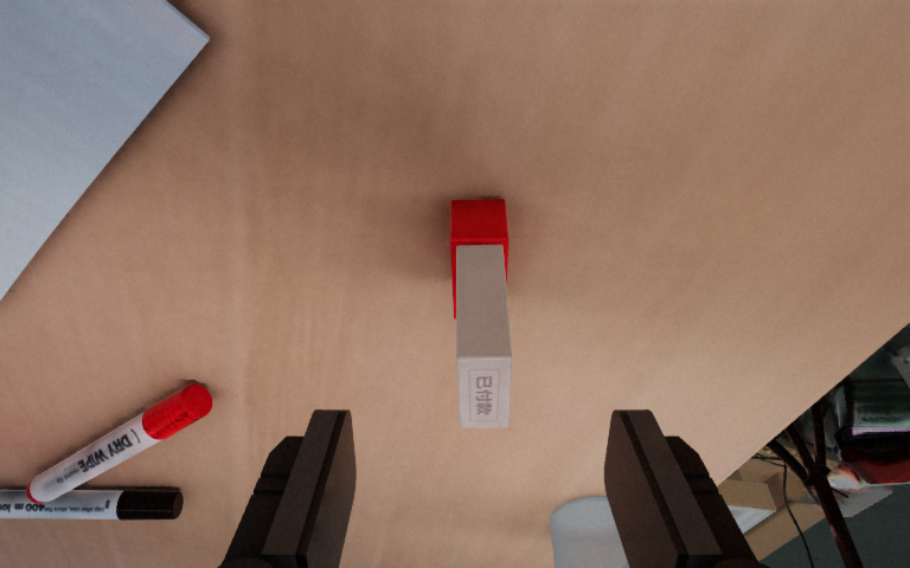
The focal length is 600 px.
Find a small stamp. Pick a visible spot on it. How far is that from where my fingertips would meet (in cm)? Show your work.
Where the fingertips would meet: pixel (481, 454), depth ≈ 12.3 cm
Small stamp: pixel (480, 236), depth ≈ 18.7 cm
Forward = object depth - fingertip depth = 18.7 - 12.3 = 6.4 cm
Right of the fingertips ≈ 0.3 cm
Down from the fingertips ≈ -5.0 cm
Distance = √(forward² + right² + down²) = √(6.4² + 0.3² + (-5.0)²) = 8.1 cm
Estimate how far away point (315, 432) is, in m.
0.112
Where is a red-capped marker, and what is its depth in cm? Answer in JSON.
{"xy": [39, 494], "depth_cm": 32.2}
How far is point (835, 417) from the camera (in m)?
1.529
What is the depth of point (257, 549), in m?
0.093
